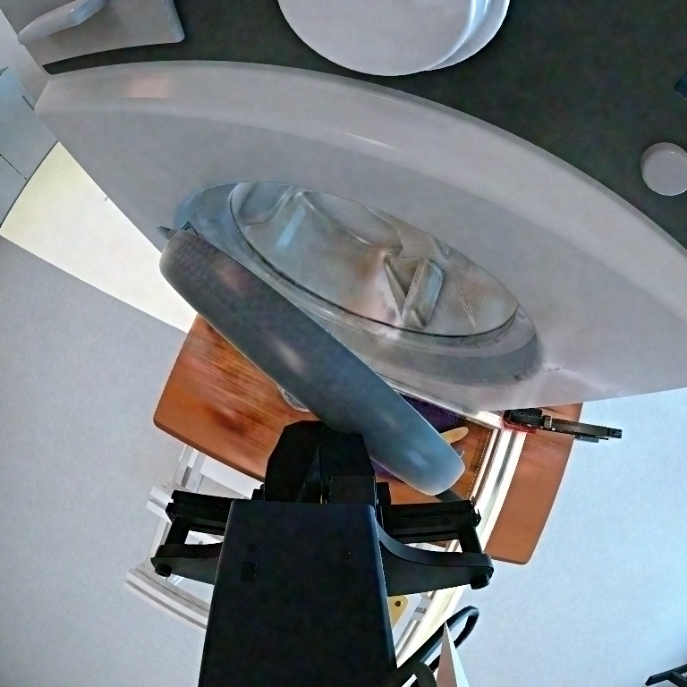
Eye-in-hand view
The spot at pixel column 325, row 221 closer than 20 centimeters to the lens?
no

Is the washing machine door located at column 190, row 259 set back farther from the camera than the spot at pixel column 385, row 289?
no

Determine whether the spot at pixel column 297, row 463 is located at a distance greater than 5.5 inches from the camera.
no

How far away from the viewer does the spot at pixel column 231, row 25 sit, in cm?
~6.5 centimeters

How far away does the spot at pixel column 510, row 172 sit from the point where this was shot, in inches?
~3.2 inches

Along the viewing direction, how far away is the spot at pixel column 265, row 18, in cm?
~6.2 centimeters

